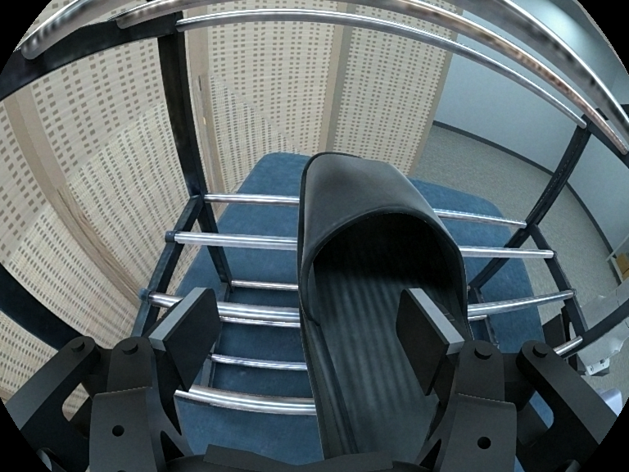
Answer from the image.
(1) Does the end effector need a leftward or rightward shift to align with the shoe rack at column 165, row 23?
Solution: left
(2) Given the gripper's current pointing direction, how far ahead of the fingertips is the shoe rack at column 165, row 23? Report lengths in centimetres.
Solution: 4.0 centimetres
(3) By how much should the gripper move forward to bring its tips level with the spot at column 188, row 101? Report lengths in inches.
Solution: 3.7 inches
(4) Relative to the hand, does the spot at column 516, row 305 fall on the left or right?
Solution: right
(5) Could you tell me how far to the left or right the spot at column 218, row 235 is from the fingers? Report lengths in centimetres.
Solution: 7.1 centimetres to the left
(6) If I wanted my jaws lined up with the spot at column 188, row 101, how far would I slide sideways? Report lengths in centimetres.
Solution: 9.8 centimetres to the left
